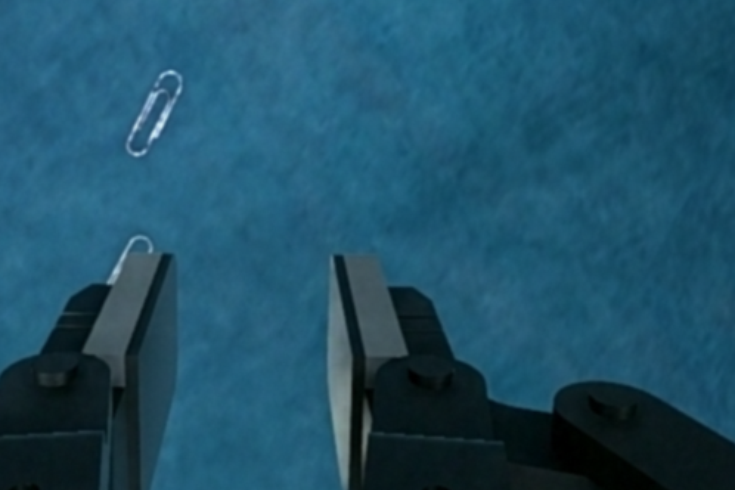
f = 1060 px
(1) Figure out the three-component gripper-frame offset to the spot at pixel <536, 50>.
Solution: right by 80 millimeters, then up by 13 millimeters, then forward by 167 millimeters
